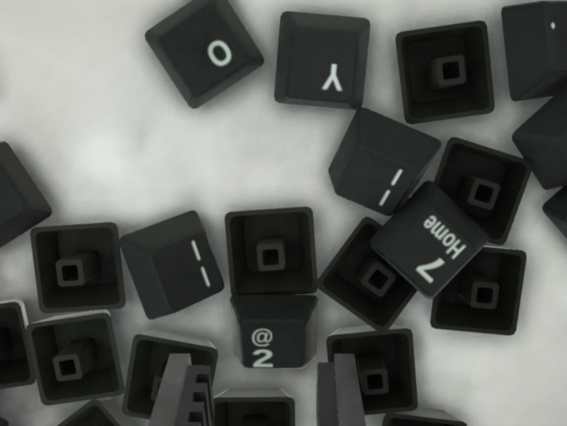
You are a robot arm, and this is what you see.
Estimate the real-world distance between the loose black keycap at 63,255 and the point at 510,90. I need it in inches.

3.9 in.

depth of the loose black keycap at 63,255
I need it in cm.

13.4 cm.

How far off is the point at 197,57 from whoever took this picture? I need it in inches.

4.7 in.

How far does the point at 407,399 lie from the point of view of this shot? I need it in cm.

13.1 cm.

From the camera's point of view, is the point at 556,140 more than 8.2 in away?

No.

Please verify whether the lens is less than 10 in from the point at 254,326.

Yes.

